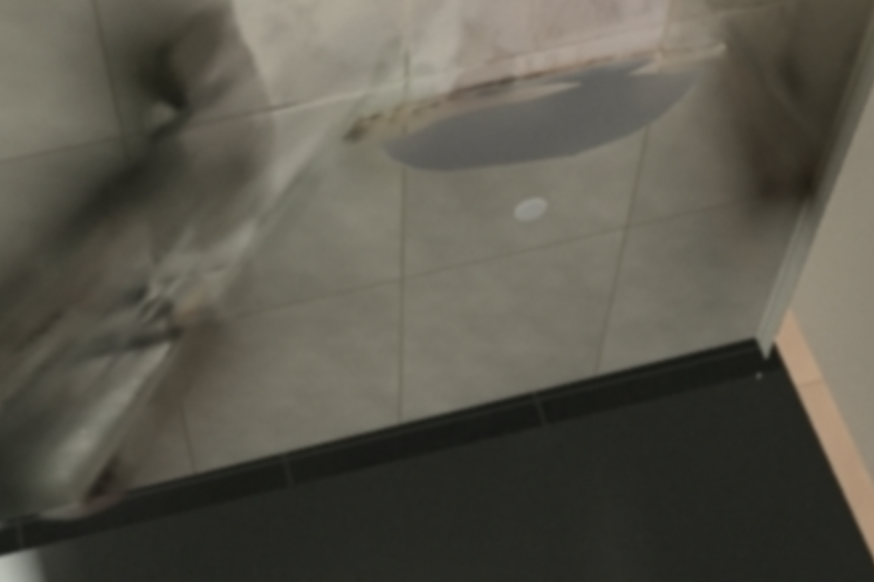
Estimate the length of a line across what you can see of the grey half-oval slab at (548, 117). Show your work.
Actual size ~ 38.4 cm
Edge pixels: (382, 151), (692, 89)
Size in pixels = sqrt((692 - 382)**2 + (151 - 89)**2) = 316 px
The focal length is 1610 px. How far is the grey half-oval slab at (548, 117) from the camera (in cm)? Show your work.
Distance = focal length * actual size / size in pixels = 1610 * 38.4 / 316 = 195.6 cm
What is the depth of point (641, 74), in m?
1.88
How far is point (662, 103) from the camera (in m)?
1.94
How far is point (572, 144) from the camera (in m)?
1.95
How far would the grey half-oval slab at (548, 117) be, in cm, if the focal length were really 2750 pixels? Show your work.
Distance = focal length * actual size / size in pixels = 2750 * 38.4 / 316 = 334.2 cm
